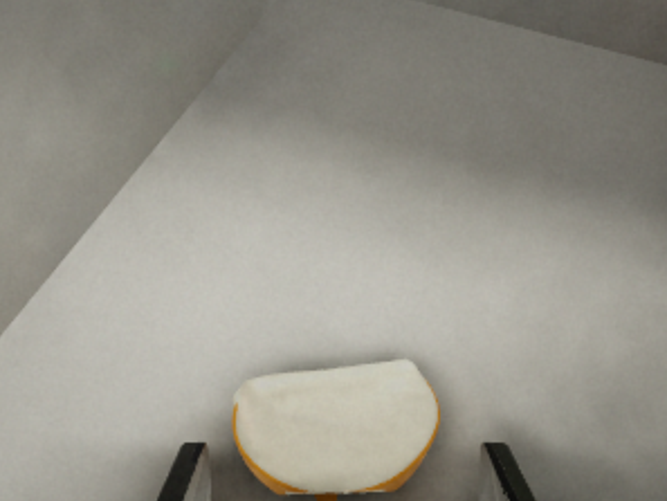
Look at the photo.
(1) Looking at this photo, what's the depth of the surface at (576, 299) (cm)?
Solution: 23.1 cm
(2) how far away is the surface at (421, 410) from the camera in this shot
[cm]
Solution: 18.8 cm
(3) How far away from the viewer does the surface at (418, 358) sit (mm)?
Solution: 218 mm
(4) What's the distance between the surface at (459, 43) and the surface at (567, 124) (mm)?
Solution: 64 mm
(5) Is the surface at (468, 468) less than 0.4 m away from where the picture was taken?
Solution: yes
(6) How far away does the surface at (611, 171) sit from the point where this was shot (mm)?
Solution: 265 mm
